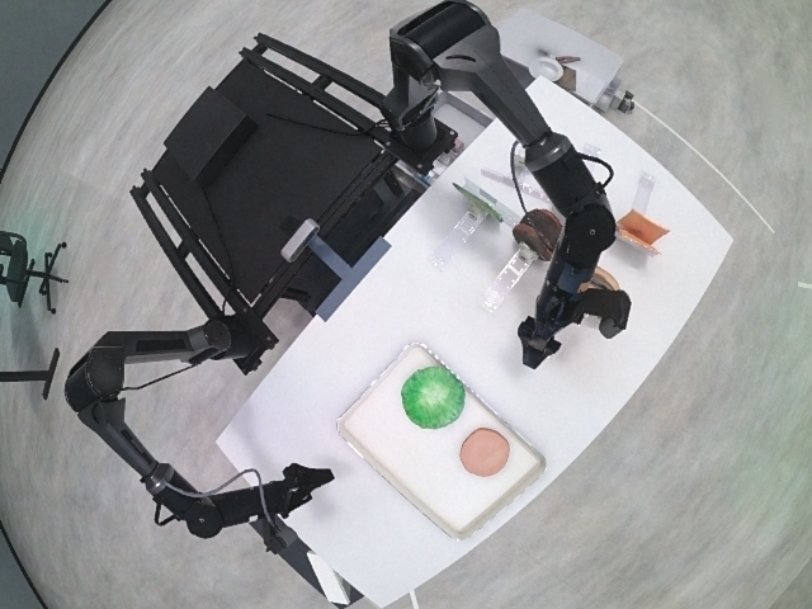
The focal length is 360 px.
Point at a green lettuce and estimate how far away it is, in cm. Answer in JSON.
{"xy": [442, 396], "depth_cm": 65.0}
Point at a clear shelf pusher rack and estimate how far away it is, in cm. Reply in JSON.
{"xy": [509, 272], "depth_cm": 66.3}
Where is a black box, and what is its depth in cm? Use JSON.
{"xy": [206, 150], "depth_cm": 81.2}
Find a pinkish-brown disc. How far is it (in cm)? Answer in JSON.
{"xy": [480, 445], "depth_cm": 63.2}
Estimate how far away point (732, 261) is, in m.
1.173
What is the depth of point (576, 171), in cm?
31.8
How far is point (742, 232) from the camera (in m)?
1.165
